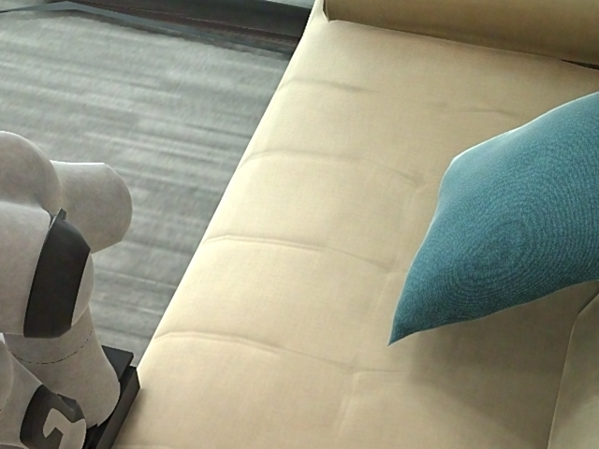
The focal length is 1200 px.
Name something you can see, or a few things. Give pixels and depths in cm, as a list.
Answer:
- blue cushion (545, 196): 151.2 cm

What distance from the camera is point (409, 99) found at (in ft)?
6.71

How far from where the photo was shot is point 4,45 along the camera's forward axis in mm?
2823

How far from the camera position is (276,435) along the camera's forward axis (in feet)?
5.18

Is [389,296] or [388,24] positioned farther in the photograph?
[388,24]

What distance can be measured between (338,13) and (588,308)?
0.83 m

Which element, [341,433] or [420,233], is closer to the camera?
[341,433]

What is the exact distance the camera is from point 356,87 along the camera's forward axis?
6.762 feet

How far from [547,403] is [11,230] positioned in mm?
888

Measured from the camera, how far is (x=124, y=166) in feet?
8.28

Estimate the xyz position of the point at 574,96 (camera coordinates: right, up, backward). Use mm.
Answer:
(472, 220, -2056)

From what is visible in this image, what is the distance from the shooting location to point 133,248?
93.03 inches

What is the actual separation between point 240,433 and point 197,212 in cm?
90.5

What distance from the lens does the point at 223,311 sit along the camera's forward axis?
5.663 ft

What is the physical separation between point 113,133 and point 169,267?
0.42 meters

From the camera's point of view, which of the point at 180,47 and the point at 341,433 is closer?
the point at 341,433

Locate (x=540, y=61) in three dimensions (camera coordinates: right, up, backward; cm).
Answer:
(42.7, 29.0, -212.1)

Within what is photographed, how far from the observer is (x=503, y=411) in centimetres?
160.7
